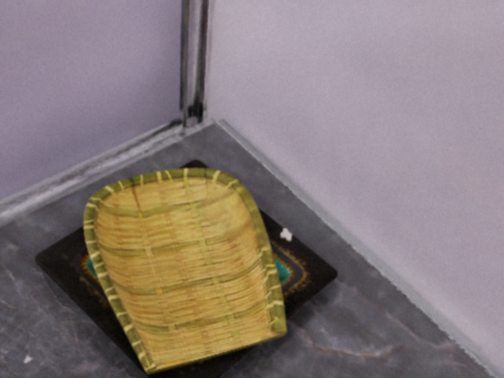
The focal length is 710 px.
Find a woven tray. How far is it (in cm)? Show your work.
Position in the image: (181, 294)
Edge pixels: (102, 287), (268, 239)
Size in pixels = sqrt((268 - 102)**2 + (287 - 239)**2) = 173 px
Real size ~ 16.2 cm
Depth = focal length * real size / size in pixels = 710 * 16.2 / 173 = 66.5 cm
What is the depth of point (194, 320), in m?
0.65
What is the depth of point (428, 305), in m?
0.74
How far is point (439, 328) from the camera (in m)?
0.70
